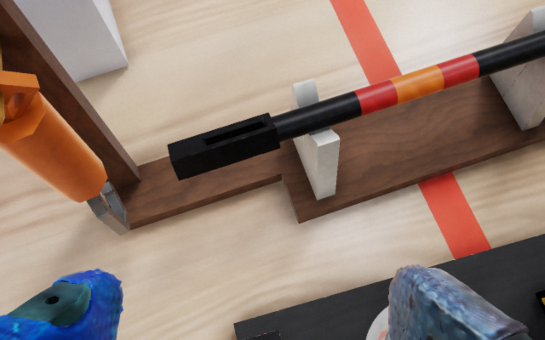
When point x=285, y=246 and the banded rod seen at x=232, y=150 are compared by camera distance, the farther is point x=285, y=246.
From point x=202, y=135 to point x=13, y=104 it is 8.7 cm.
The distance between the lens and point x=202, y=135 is 21.7 cm.
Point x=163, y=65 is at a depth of 30.5 cm.
